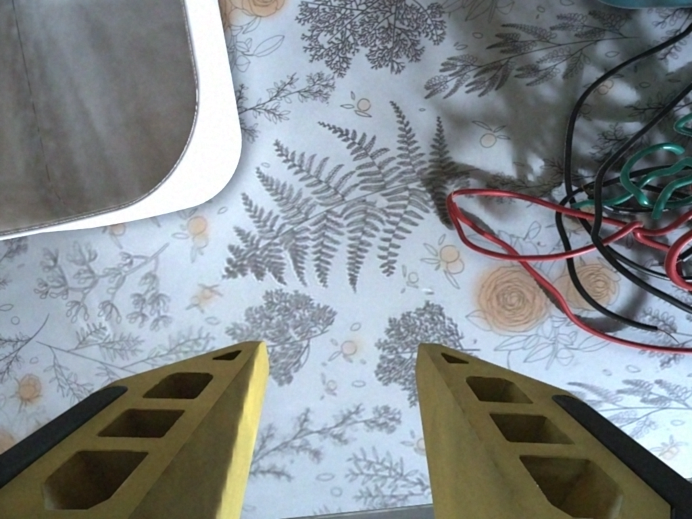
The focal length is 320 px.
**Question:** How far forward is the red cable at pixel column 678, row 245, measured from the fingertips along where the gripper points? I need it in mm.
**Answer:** 47

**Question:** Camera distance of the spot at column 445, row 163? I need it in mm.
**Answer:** 183

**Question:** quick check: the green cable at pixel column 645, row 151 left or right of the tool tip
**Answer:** right

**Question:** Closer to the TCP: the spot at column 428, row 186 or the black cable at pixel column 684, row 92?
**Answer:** spot at column 428, row 186

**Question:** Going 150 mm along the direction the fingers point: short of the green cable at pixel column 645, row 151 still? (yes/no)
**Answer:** no

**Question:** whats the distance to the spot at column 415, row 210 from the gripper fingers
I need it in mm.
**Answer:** 114

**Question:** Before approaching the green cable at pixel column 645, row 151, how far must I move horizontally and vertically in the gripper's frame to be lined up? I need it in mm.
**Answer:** right by 139; up by 44

